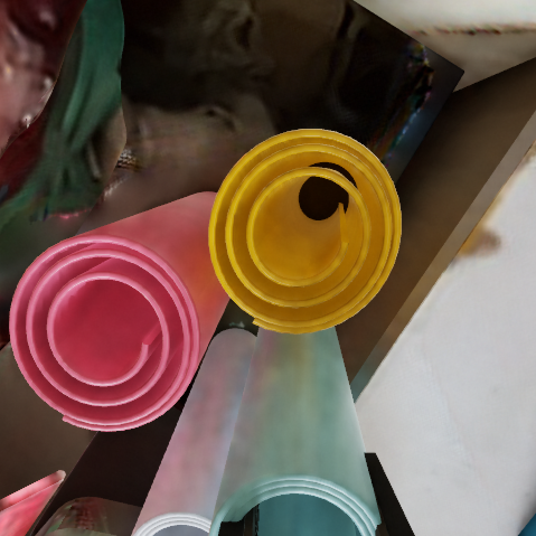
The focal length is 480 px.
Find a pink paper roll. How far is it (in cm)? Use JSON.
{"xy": [95, 325], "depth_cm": 17.6}
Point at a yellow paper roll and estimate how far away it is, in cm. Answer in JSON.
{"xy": [263, 234], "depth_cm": 16.8}
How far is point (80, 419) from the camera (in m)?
0.15
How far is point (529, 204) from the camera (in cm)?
21.4
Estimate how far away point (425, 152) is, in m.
0.40
